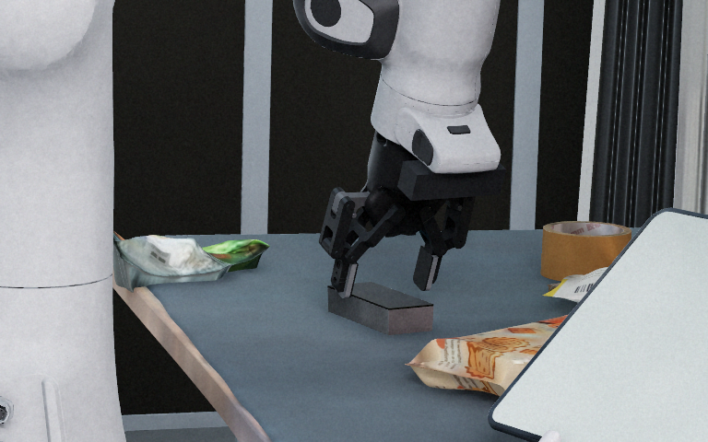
Q: Say the depth of pixel 493,377. Report lengths in m. No need to be exact. Use a full sentence.
A: The camera is separated from pixel 493,377 by 1.9 meters.
Q: Nearer to camera: the black block at pixel 409,314, or pixel 688,397? Use a full sentence.
A: Between the black block at pixel 409,314 and pixel 688,397, the one more in the foreground is pixel 688,397.
Q: Ranking pixel 319,41 and pixel 696,412 by distance from the camera, which comes out farther? Use a full sentence.
A: Of the two, pixel 319,41 and pixel 696,412, the farther is pixel 319,41.
